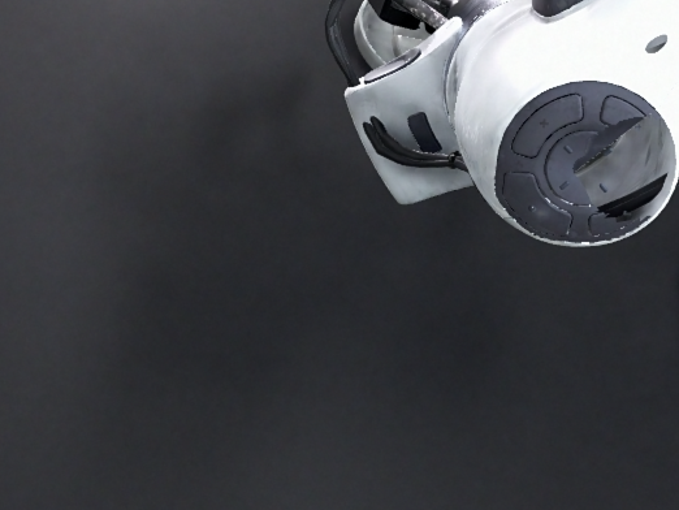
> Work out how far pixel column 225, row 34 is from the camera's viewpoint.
About 99.0 cm
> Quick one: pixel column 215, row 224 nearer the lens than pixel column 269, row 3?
Yes
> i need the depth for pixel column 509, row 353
About 88.8 cm
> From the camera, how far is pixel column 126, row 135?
About 90.1 cm
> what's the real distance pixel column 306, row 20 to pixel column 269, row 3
About 2.6 cm
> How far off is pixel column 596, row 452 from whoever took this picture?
About 86.0 cm
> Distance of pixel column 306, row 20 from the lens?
About 102.6 cm
